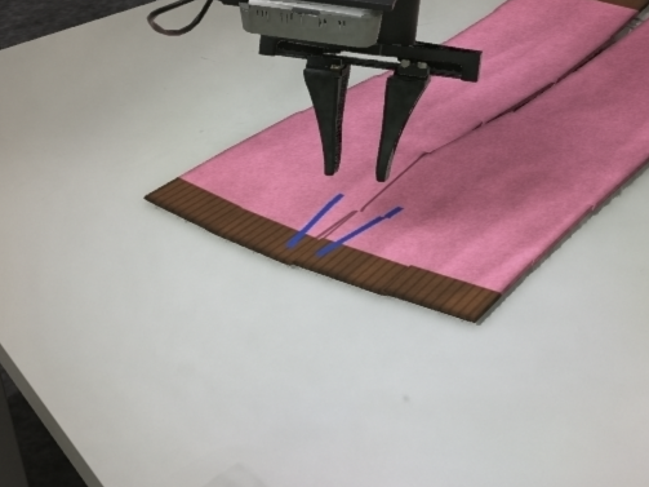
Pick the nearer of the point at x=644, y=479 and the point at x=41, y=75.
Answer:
point at x=644, y=479
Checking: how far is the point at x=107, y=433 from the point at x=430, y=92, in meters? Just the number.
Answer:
0.44
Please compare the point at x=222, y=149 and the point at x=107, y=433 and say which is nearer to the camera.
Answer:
point at x=107, y=433
